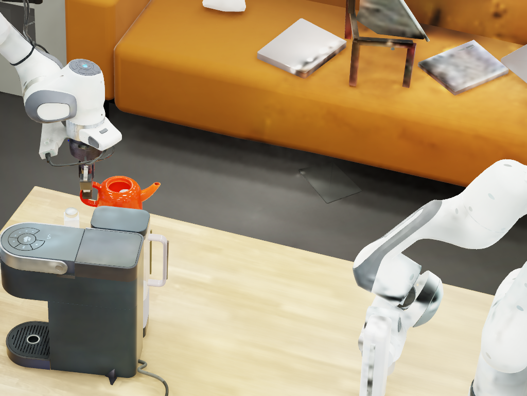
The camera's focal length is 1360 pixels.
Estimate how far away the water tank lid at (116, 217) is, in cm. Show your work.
Physical span ~ 12.2 cm
Edge pixels: (92, 214), (149, 223)
Span in pixels = sqrt((149 - 92)**2 + (223 - 214)**2) = 58 px
Depth = focal length * physical span / span in pixels = 1360 * 12.2 / 58 = 286.1 cm
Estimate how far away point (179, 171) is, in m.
4.805
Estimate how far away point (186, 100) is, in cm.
464.9
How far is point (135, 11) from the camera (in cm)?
482.2
